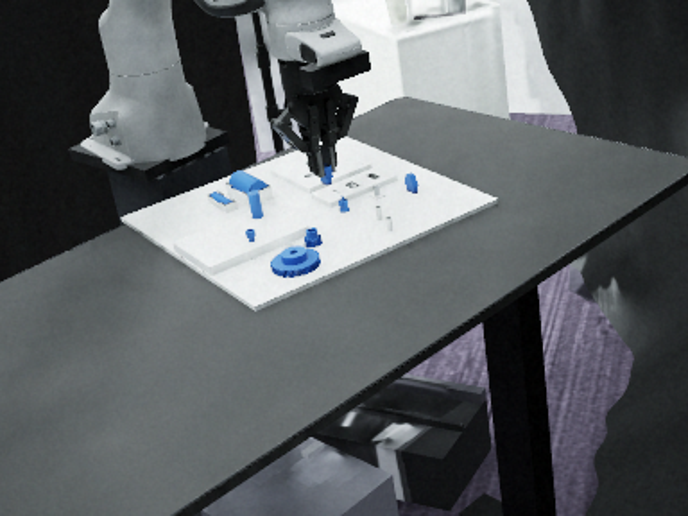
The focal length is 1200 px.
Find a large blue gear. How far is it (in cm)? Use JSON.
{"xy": [292, 267], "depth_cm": 149.5}
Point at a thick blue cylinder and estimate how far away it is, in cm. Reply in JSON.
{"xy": [249, 183], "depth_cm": 169.5}
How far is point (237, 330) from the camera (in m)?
1.405
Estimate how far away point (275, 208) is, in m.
1.651
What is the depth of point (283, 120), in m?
1.553
